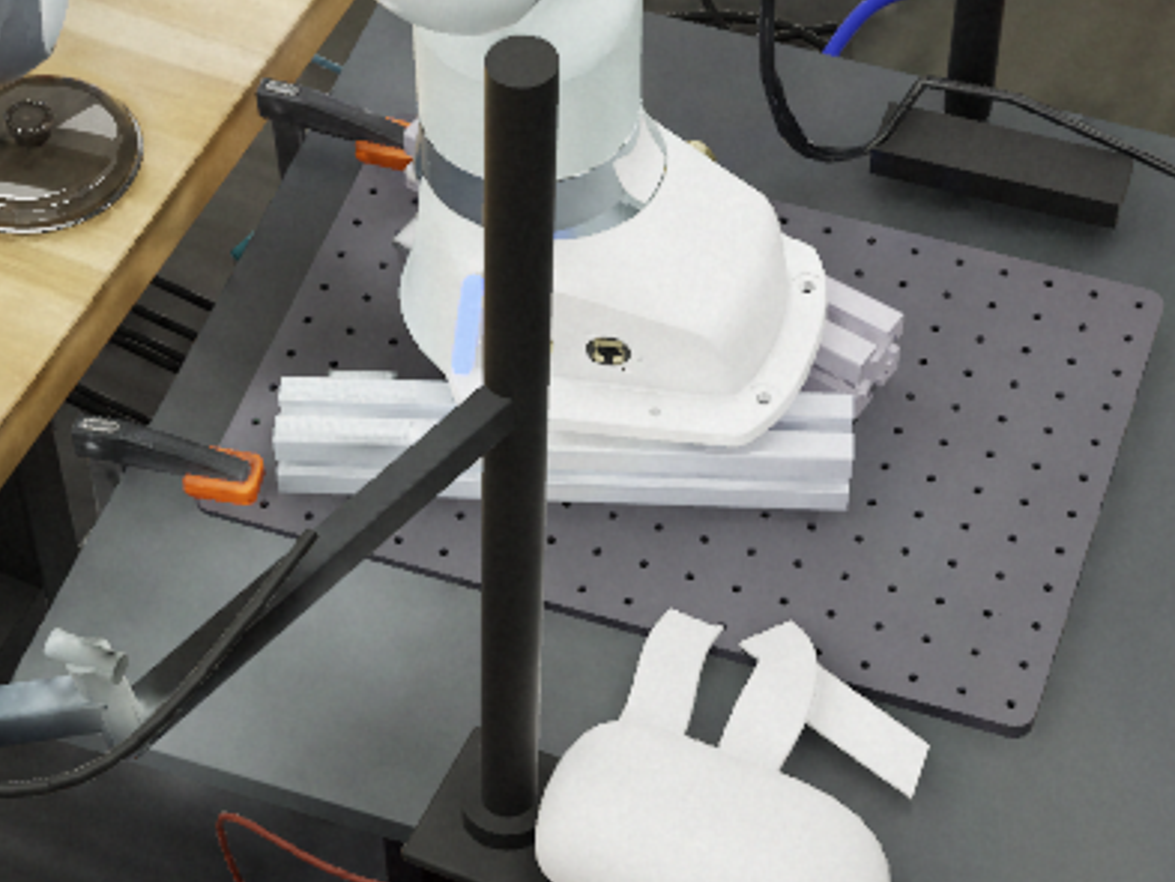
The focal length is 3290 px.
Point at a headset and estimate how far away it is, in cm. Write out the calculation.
Pixel: (617, 832)
Opposite edges: (611, 723), (887, 861)
Size in pixels = sqrt((887 - 611)**2 + (861 - 723)**2) = 309 px
True size ~ 14.8 cm
Depth = focal length * true size / size in pixels = 3290 * 14.8 / 309 = 157.6 cm
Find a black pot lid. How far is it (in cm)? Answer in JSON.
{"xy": [31, 168], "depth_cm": 187.8}
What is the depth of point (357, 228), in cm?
185.2
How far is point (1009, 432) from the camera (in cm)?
175.5
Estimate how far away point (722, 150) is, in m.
1.90
